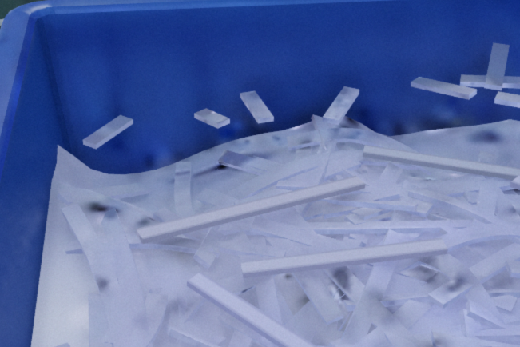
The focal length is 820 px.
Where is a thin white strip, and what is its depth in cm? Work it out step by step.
Pixel: (417, 252)
Edges: (241, 270), (445, 245)
Size in pixels = √((445 − 241)² + (270 − 245)²) = 206 px
Real size ≈ 4.5 cm
Distance from the camera = focal length × real size / size in pixels = 820 × 4.5 / 206 = 17.9 cm
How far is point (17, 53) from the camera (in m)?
0.197
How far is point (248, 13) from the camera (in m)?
0.225
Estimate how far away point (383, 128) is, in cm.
24.3
